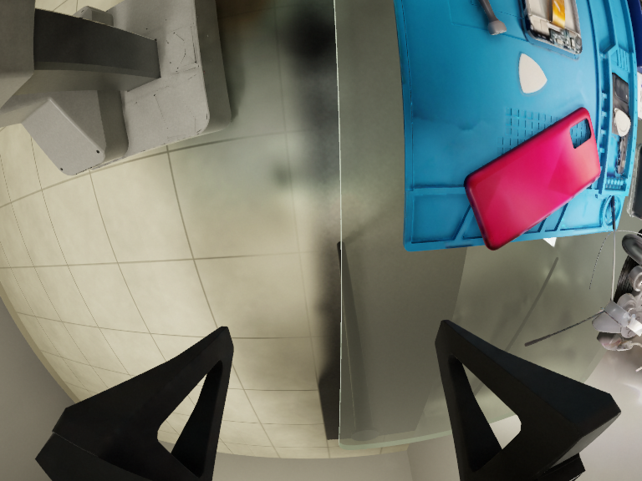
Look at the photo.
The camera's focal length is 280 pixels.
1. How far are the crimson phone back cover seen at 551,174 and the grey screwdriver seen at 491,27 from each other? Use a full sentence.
Between the crimson phone back cover seen at 551,174 and the grey screwdriver seen at 491,27, the distance is 0.133 m.
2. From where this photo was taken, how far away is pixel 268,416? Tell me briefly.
Along the camera's viewing axis, pixel 268,416 is 1.599 m out.
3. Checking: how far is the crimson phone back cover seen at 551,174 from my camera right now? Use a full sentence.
The camera sees the crimson phone back cover seen at 551,174 at a depth of 0.181 m.
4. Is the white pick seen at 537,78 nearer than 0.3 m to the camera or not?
yes
